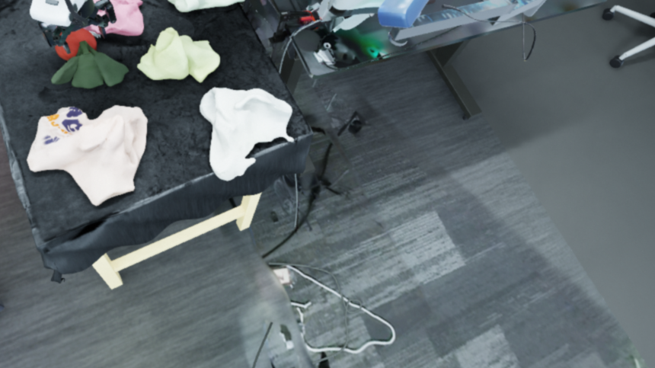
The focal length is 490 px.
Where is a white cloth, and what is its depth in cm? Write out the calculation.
Position in the image: (236, 109)
Edges: (211, 135), (288, 121)
Size in the image = √((288 − 211)² + (135 − 121)²) = 78 px
Actual size ≈ 17.6 cm
Distance from the camera = focal length × actual size / size in the image = 490 × 17.6 / 78 = 110.6 cm
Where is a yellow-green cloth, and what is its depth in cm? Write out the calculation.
Position in the image: (189, 59)
Edges: (149, 48), (212, 71)
Size in the image = √((212 − 149)² + (71 − 48)²) = 67 px
Actual size ≈ 15.2 cm
Distance from the camera = focal length × actual size / size in the image = 490 × 15.2 / 67 = 111.2 cm
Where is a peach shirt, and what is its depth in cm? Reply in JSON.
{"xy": [92, 148], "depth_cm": 92.5}
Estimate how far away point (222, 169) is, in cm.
104.1
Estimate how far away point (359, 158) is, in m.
2.170
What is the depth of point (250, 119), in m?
1.087
